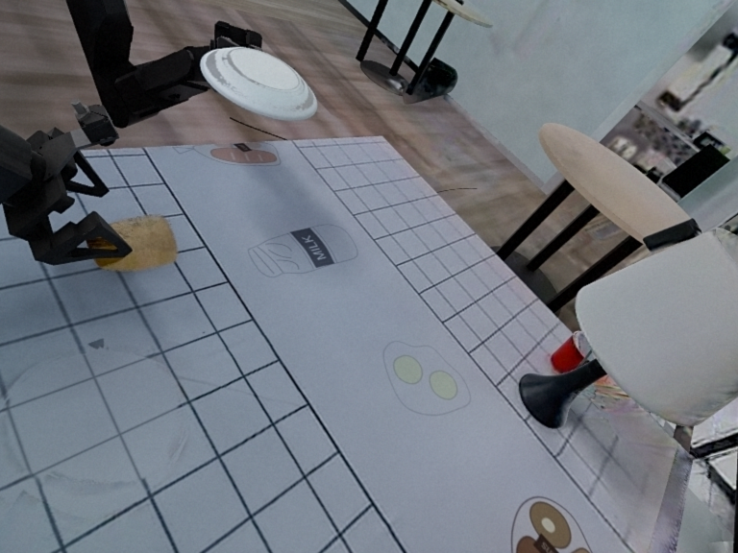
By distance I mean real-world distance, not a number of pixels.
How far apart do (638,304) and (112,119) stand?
1.042 meters

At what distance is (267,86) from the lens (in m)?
0.503

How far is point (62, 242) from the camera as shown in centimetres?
38.6

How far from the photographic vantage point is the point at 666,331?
0.454 meters

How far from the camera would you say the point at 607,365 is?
494 millimetres

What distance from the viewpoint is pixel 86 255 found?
1.387 feet

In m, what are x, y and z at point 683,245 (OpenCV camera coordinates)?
(0.387, -0.039, 0.483)

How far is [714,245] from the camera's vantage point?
17.42 inches

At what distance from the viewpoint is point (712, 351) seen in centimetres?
43.1

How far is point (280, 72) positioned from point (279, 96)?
0.059m

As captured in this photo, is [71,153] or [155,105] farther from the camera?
[155,105]

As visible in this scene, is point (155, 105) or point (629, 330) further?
point (155, 105)

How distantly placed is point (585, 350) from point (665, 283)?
0.330m

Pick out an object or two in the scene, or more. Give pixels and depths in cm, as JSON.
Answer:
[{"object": "table lamp", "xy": [732, 311], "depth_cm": 41.5}, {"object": "white plate", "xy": [253, 88], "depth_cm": 49.5}]

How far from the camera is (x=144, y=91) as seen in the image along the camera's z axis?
2.576ft

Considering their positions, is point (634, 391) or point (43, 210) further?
point (634, 391)

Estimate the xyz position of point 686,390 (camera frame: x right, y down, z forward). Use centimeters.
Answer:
(36.8, 13.2, 45.5)

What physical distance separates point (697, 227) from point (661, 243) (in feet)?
0.136
